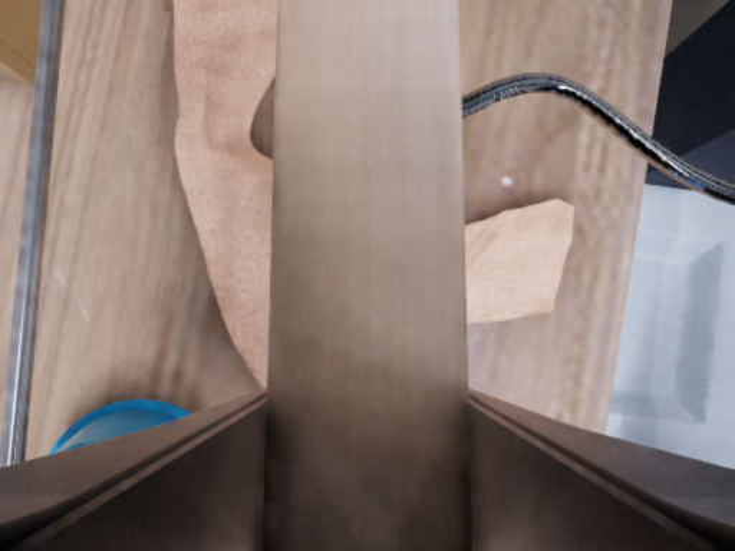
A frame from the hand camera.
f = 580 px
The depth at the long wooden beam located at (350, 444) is 7.7 cm.
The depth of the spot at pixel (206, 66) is 22.6 cm.
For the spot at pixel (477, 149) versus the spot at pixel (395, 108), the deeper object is the spot at pixel (477, 149).
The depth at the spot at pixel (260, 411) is 7.4 cm.
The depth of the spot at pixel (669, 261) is 75.6 cm.
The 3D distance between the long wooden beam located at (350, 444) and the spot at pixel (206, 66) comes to 19.2 cm.
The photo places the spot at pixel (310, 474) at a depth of 7.6 cm.
